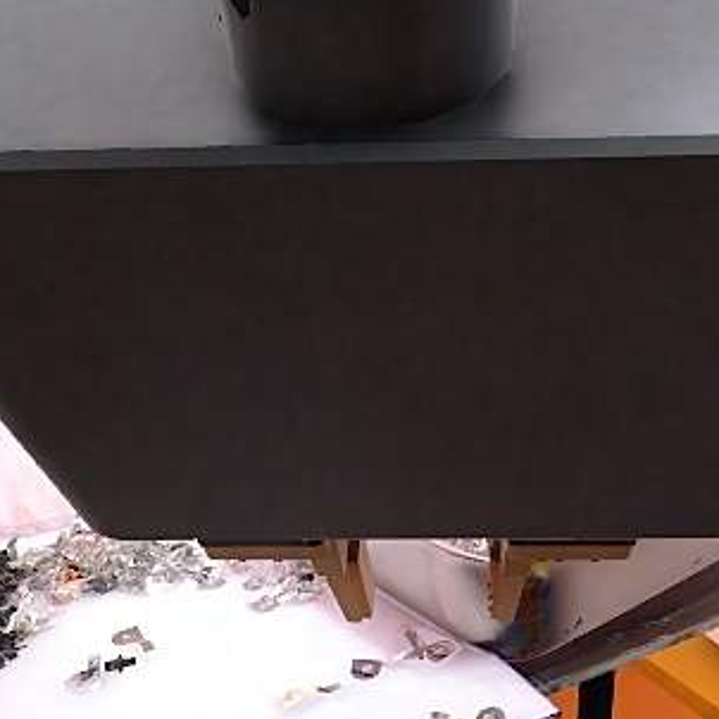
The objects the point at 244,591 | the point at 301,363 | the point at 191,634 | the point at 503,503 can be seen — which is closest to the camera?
the point at 301,363

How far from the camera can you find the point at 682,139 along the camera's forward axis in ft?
0.31

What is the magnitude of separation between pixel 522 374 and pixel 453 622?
186mm

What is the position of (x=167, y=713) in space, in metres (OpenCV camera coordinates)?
(-0.064, 0.118, 0.261)

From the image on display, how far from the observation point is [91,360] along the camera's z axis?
0.413 feet

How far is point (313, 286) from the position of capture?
11.1 centimetres

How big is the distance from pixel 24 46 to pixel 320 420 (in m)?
0.06

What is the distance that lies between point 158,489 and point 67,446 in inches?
0.69

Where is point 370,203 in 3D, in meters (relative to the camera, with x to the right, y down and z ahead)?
(0.002, -0.018, 0.101)

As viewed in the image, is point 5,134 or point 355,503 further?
point 355,503

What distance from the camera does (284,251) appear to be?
0.11 meters

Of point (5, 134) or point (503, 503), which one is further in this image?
point (503, 503)

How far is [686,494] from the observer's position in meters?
0.14

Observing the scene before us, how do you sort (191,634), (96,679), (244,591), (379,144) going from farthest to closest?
(244,591), (191,634), (96,679), (379,144)

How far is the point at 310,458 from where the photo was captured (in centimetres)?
14.1

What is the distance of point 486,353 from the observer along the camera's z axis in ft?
0.39

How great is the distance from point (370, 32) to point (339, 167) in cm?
1.4

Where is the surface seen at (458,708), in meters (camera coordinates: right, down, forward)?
(0.032, 0.113, 0.248)

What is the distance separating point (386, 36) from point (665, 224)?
3.8 cm

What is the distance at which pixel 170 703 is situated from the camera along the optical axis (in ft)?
0.87

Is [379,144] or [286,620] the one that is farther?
[286,620]

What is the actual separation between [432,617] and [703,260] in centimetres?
22.2

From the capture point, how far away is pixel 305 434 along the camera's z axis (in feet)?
0.45
